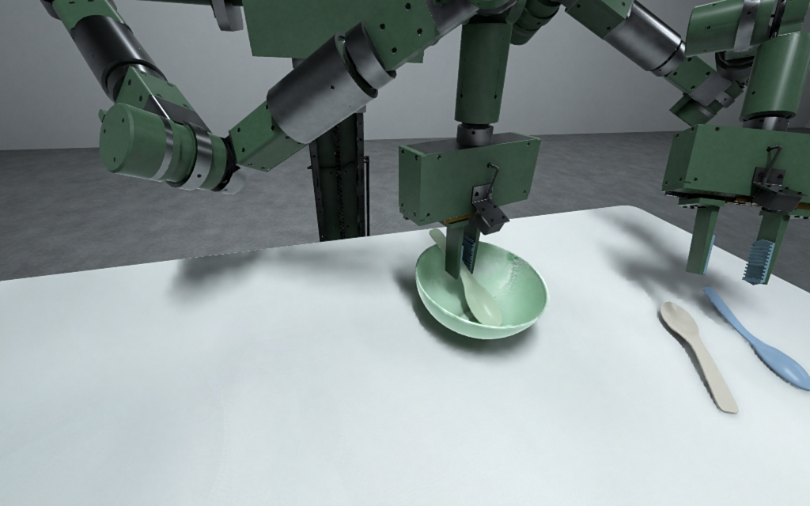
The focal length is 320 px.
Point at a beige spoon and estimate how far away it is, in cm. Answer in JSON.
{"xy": [684, 319], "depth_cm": 42.5}
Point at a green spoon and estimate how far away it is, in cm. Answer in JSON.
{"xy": [488, 307], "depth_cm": 40.1}
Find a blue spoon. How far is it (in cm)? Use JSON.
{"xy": [792, 371], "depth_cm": 36.2}
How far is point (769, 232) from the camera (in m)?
0.369
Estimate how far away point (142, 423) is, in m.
0.288
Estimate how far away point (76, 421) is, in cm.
28.6
